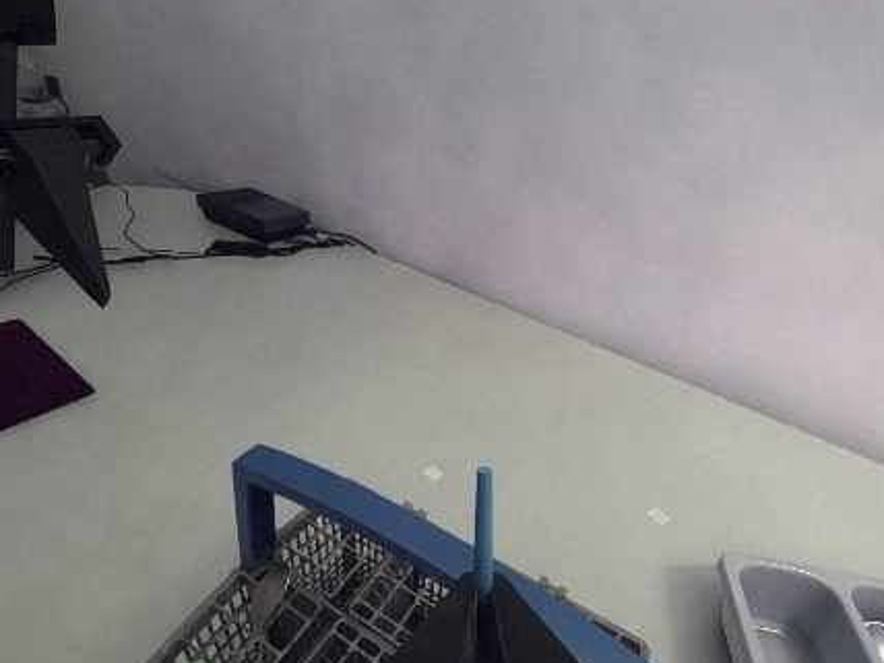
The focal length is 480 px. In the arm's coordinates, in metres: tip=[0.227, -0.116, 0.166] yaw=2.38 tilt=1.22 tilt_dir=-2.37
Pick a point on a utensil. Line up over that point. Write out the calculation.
Utensil: pixel (259, 610)
Where the gripper would land: below the picture
Error right in the picture ≈ -0.100 m
Error up in the picture ≈ 0.067 m
Picture right, in the arm's axes = (cos(yaw), sin(yaw)) = (cos(2.38), sin(2.38)) = (-0.724, 0.690)
Picture up, in the arm's axes = (-sin(yaw), cos(yaw)) = (-0.690, -0.724)
Move = error right · picture right + error up · picture up = -0.100 · (-0.724, 0.690) + 0.067 · (-0.690, -0.724) = (0.026, -0.118) m
Target = tip + move = (0.227, -0.116) + (0.026, -0.118) = (0.253, -0.234) m
Distance to move = √(0.026² + (-0.118)²) = 0.121 m
Lined up before the move (within 0.02 m)? 0.121 ≥ 0.02, so no
